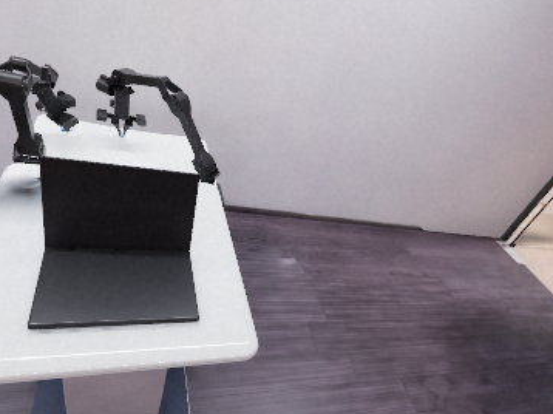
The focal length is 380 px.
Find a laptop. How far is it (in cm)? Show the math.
Location: (119, 268)
Endpoints: (113, 325), (115, 163)
Size in the image = sqrt((115 - 113)^2 + (325 - 163)^2) = 162 px
True size: about 40.9 cm
Depth = focal length * true size / size in the image = 380 * 40.9 / 162 = 95.9 cm
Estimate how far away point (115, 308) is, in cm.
93.5
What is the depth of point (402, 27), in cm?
211.4
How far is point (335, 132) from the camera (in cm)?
246.3
